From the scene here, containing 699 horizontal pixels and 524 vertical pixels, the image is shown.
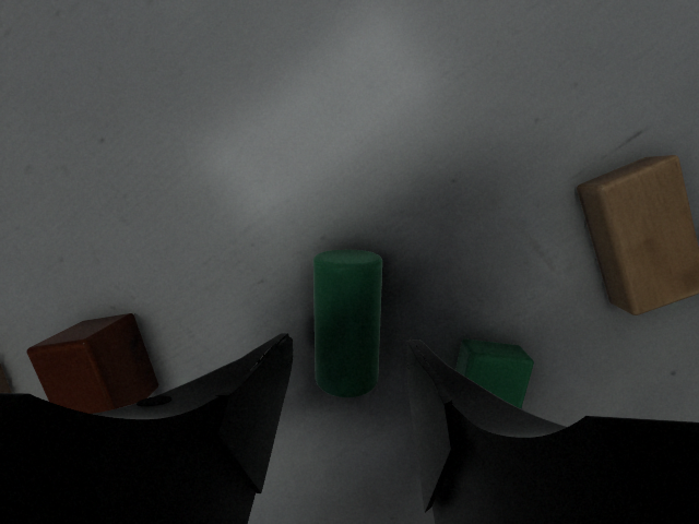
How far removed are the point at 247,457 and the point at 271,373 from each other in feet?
0.089

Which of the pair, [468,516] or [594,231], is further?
[594,231]

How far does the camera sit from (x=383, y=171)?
0.499ft

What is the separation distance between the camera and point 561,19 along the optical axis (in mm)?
134

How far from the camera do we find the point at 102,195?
6.37 inches

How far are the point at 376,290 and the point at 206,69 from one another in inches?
4.79

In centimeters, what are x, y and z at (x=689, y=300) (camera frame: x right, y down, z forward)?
(16.3, 1.9, 15.9)

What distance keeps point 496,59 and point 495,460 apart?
0.149m

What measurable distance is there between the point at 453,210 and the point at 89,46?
178 millimetres

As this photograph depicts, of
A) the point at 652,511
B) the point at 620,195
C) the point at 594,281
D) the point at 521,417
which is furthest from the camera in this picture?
the point at 594,281

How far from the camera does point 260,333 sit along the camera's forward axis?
175mm

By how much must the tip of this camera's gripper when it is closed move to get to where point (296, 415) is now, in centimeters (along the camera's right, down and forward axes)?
(-2.9, 5.6, 4.5)

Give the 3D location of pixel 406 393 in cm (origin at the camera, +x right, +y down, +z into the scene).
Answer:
(3.1, 7.1, 18.0)

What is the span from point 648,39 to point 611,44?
0.047 ft

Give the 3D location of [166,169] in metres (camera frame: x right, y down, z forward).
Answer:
(-0.087, -0.044, 0.157)

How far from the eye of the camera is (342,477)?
196 millimetres

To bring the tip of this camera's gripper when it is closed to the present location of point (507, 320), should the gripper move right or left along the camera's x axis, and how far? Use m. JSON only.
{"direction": "right", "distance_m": 0.080}

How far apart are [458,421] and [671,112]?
162 mm

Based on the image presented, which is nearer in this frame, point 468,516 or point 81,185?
point 468,516

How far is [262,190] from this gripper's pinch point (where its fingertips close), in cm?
7.7

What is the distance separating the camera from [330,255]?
0.479ft

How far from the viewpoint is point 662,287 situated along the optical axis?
0.141m

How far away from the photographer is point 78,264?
171 millimetres

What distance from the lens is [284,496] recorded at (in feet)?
0.661

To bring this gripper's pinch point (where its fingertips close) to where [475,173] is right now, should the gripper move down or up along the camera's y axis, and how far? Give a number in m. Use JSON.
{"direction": "up", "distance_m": 0.071}

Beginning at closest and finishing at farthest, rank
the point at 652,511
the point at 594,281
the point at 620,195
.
the point at 652,511, the point at 620,195, the point at 594,281
